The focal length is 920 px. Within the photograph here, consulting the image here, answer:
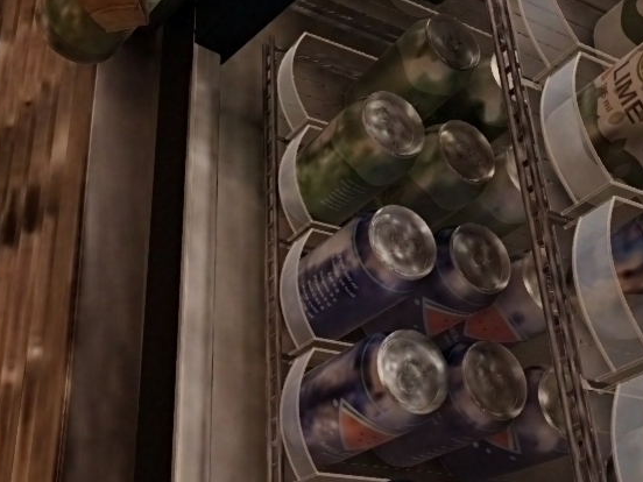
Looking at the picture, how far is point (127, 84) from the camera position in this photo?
0.836 meters

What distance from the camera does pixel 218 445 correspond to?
68.5 cm

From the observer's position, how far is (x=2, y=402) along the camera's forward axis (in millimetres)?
764

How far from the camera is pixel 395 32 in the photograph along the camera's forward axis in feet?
3.425

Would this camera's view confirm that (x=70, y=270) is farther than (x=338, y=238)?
Yes

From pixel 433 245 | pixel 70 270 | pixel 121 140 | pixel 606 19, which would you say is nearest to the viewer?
pixel 606 19

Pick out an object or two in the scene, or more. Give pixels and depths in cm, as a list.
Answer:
- blue can [352, 290]: 62.0 cm
- green can [355, 143]: 64.8 cm

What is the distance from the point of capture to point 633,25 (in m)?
0.562

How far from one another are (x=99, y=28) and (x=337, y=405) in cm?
31.0

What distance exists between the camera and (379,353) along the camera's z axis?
56.6 cm

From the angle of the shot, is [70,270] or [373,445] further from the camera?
[70,270]

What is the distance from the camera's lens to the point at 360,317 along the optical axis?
2.118ft

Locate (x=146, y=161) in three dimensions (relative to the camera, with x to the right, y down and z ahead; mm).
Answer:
(-155, -71, 815)

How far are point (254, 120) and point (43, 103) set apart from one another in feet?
0.726

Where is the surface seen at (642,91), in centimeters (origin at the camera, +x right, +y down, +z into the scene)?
(16.0, -7.5, 45.4)

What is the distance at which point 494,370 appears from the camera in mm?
615

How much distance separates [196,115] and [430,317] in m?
0.268

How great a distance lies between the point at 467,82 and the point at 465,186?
11.4 centimetres
